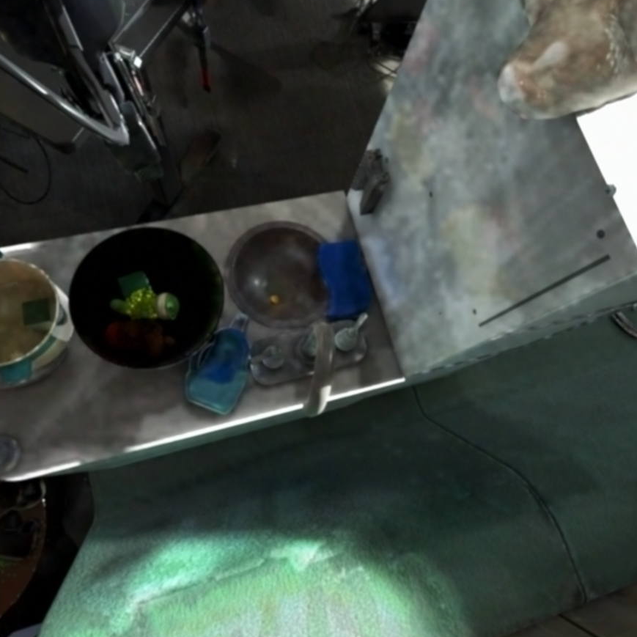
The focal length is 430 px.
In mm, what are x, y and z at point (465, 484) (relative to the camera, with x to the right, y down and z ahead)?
(238, 271, 708)

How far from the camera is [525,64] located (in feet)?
0.826

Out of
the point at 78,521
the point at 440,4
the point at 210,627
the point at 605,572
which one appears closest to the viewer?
the point at 440,4

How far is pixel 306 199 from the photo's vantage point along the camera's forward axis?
2.170 ft

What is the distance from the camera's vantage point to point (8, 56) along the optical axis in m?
0.758

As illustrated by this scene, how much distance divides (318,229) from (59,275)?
36.3 cm

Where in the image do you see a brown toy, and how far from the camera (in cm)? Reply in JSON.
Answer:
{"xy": [142, 337], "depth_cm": 49.9}

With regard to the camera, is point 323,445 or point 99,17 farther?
point 323,445

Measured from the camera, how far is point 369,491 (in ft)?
2.438

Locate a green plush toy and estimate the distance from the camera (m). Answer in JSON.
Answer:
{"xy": [135, 305], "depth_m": 0.502}

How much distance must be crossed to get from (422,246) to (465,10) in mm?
207

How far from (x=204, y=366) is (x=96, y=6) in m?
0.369

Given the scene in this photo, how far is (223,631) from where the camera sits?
0.547m

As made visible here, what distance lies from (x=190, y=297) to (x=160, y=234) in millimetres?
85

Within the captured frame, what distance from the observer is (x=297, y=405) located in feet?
1.865

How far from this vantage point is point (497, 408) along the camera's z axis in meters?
0.988

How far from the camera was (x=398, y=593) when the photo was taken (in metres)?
0.587

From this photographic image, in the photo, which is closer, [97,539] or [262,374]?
[262,374]

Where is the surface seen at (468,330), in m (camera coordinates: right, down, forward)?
(0.145, 0.012, 0.428)
